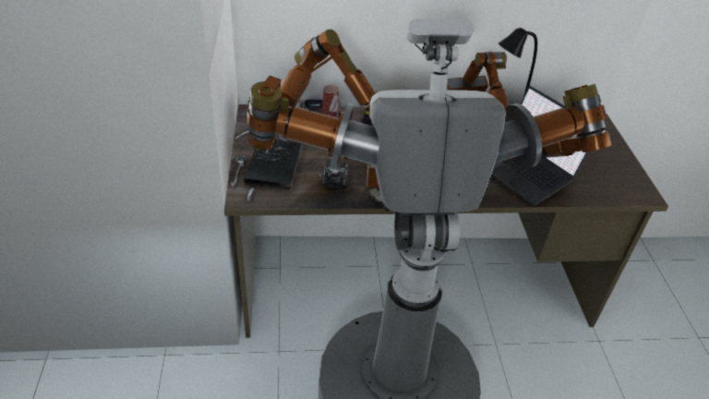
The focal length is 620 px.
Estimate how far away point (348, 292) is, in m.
2.762
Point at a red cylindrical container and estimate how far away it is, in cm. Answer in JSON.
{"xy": [330, 106], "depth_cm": 239.9}
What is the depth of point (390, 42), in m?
2.339
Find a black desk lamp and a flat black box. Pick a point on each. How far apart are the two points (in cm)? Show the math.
Black desk lamp: pixel (519, 36), depth ≈ 214.0 cm
Flat black box: pixel (284, 170), depth ≈ 214.5 cm
Gap in the image plane ≈ 92.9 cm
Depth gap = 214.5 - 214.0 = 0.5 cm
Straight-line distance = √(gap in the image plane² + depth gap²) = √(92.9² + 0.5²) = 92.9 cm
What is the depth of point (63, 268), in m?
2.150
